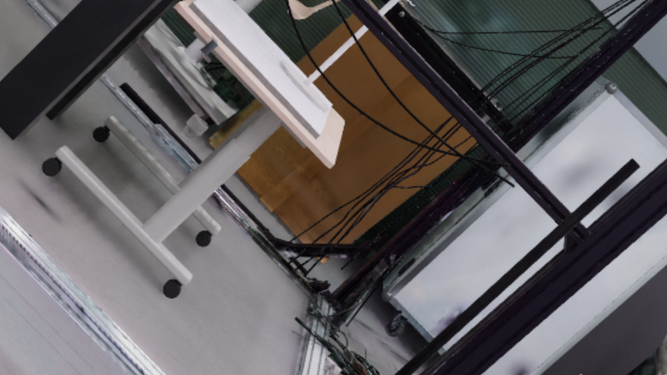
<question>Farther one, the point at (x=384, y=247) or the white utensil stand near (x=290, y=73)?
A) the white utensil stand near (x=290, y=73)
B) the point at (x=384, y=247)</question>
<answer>B</answer>
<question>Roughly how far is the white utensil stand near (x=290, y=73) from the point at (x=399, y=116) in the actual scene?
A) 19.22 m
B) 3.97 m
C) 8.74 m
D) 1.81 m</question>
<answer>D</answer>
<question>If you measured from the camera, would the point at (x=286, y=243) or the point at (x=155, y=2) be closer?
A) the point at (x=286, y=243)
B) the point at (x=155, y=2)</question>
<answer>B</answer>
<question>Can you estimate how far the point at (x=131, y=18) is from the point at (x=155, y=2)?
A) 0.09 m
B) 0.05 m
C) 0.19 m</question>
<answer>A</answer>
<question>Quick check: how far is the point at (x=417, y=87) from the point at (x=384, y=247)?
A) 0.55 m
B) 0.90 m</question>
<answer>B</answer>
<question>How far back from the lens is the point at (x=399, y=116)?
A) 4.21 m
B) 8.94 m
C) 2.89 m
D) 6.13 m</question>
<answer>D</answer>
